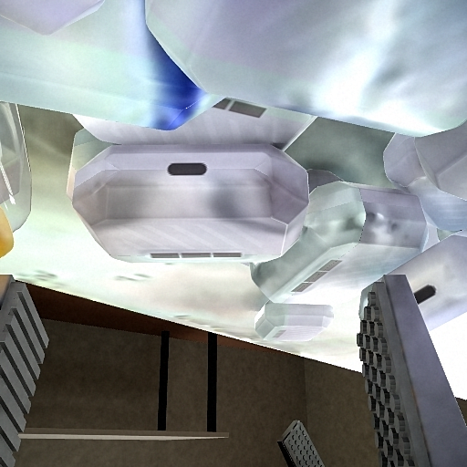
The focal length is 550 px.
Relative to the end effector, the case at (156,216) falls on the left.
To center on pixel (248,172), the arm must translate right.
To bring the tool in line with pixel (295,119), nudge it right.
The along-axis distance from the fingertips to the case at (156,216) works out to 0.9 cm.
